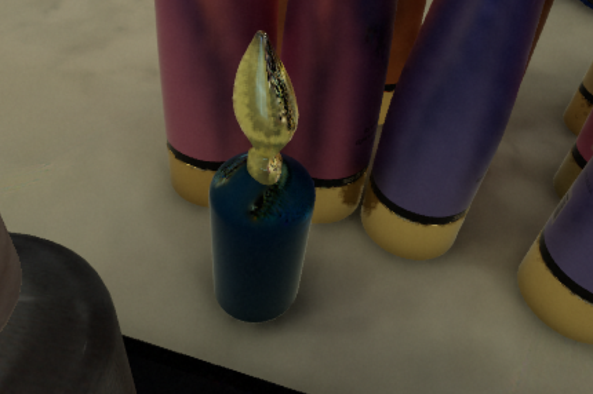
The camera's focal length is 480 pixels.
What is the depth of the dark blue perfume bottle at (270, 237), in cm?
16.2
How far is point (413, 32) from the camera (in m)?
0.26
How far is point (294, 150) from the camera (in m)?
0.20
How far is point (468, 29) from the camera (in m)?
0.14
